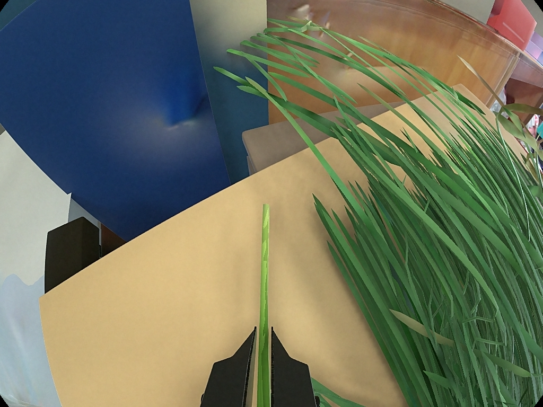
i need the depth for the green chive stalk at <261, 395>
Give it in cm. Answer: 7.7
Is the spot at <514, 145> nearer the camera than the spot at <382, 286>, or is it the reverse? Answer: spot at <382, 286>
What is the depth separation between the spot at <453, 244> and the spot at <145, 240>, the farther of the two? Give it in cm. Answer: 6.5
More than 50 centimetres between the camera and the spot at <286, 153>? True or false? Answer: false
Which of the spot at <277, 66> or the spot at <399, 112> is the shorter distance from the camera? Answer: spot at <277, 66>
